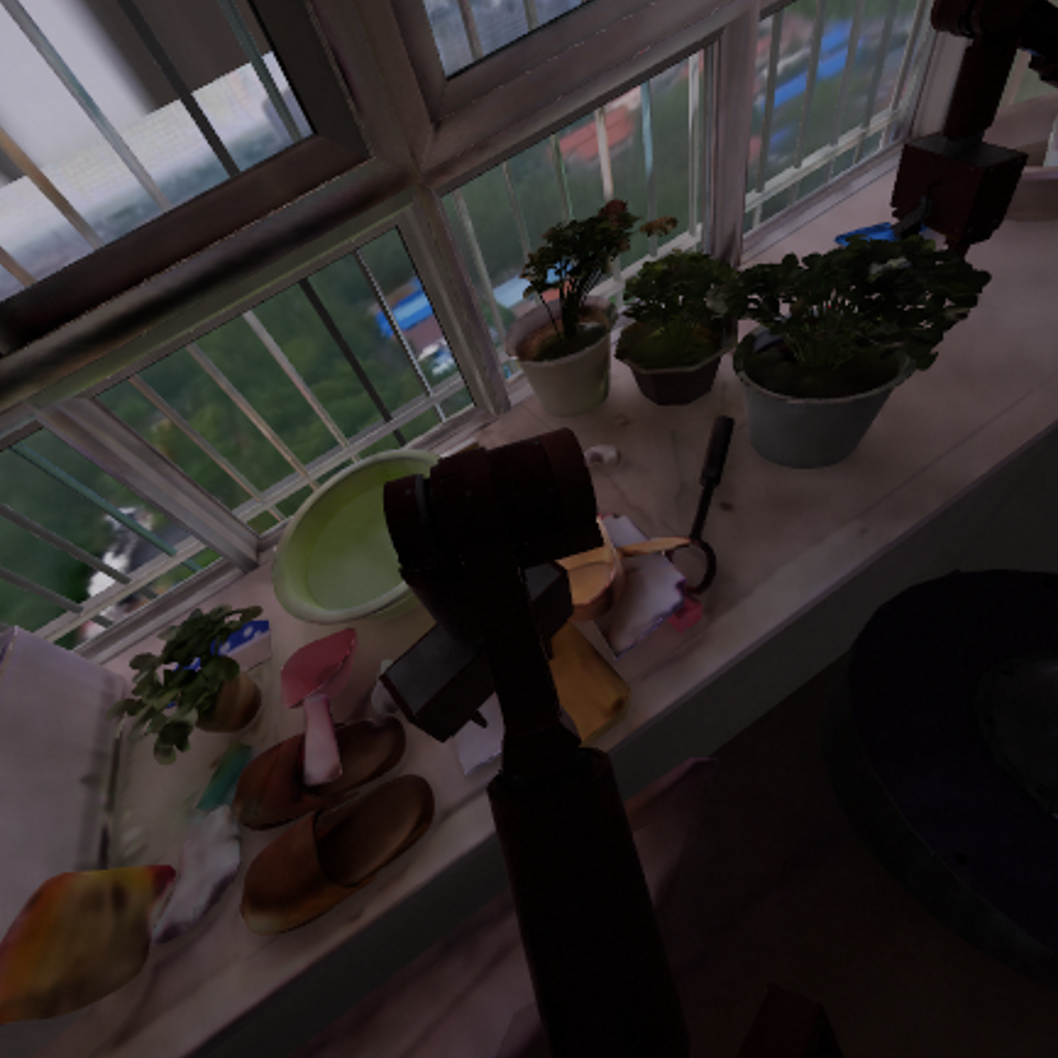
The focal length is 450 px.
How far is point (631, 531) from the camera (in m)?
0.693
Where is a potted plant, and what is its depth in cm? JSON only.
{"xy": [817, 365], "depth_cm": 64.7}
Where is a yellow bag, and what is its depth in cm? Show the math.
Position in the image: (54, 968)
Opposite edges: (17, 916), (126, 982)
Apparent size = sqrt((126 - 17)^2 + (982 - 916)^2) = 127 px
Actual size: about 14.9 cm
Distance = focal length * actual size / apparent size = 450 * 14.9 / 127 = 52.8 cm
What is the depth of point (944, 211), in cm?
61.4
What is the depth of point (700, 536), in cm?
67.2
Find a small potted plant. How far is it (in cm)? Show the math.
Position in the image: (675, 370)
Opposite edges: (673, 405), (679, 249)
Apparent size = sqrt((679 - 673)^2 + (405 - 249)^2) = 156 px
Actual size: about 27.9 cm
Distance = focal length * actual size / apparent size = 450 * 27.9 / 156 = 80.5 cm
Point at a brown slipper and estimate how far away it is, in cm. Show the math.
Position in the image: (309, 890)
Opposite edges: (309, 814), (361, 889)
Apparent size = sqrt((361 - 309)^2 + (889 - 814)^2) = 91 px
Actual size: about 10.4 cm
Distance = focal length * actual size / apparent size = 450 * 10.4 / 91 = 51.4 cm
